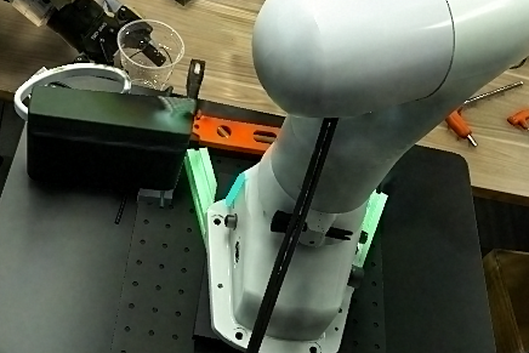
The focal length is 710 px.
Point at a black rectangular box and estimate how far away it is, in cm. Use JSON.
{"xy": [56, 137], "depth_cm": 74.5}
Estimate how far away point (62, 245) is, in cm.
79.0
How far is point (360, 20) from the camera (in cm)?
48.2
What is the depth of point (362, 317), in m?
0.82
